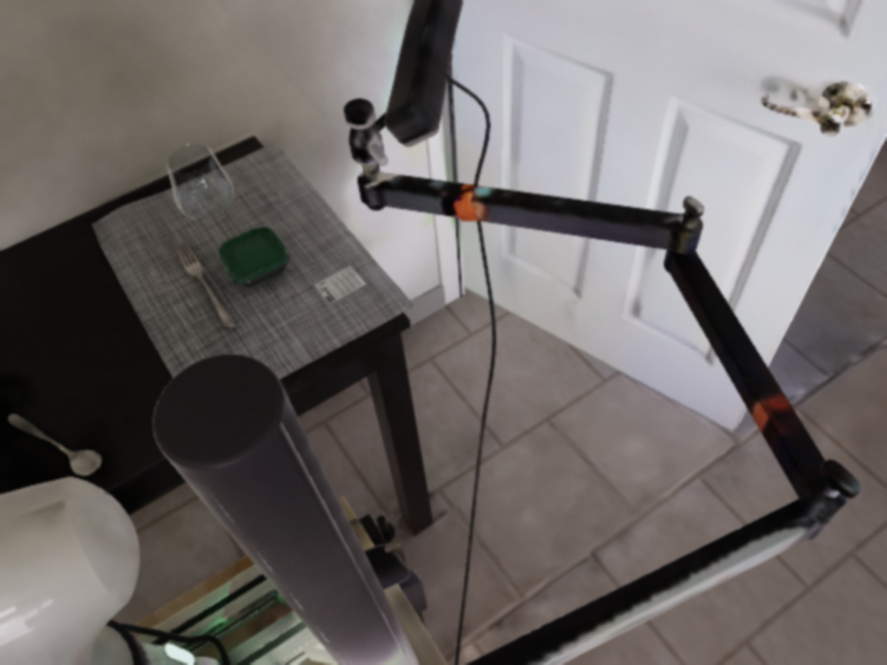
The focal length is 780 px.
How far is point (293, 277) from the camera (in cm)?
114.8
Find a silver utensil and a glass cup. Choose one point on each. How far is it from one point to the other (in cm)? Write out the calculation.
Silver utensil: at (76, 460), depth ≈ 98.5 cm
Glass cup: at (193, 190), depth ≈ 115.4 cm
Difference in the image plane ≈ 38.5 cm
Depth difference = 115.4 − 98.5 = 16.9 cm
Distance = √(difference in the image plane² + depth difference²) = √(38.5² + 16.9²) = 42.0 cm
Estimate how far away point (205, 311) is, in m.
1.120
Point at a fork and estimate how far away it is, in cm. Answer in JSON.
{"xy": [197, 272], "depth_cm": 116.2}
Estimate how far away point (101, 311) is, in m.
1.134
